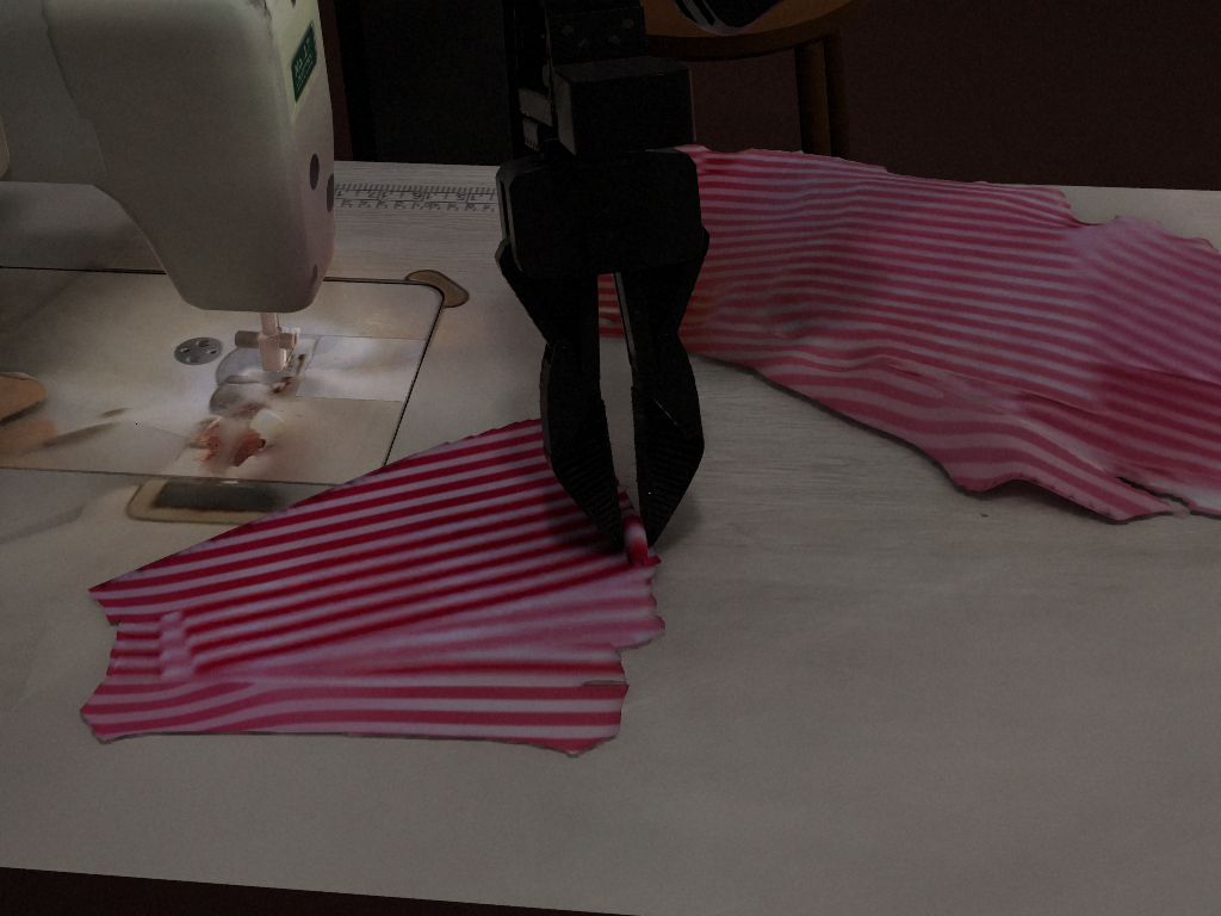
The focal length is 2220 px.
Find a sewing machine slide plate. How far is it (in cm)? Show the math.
Pixel: (341, 365)
Opposite edges: (309, 365), (415, 370)
Span in the image = √((415 - 309)² + (370 - 365)²) = 106 px
True span ≈ 5.5 cm
Depth = focal length · true span / span in the image = 2220 · 5.5 / 106 = 115.2 cm
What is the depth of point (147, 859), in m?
0.846
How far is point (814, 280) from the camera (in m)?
1.136
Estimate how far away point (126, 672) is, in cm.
93.2
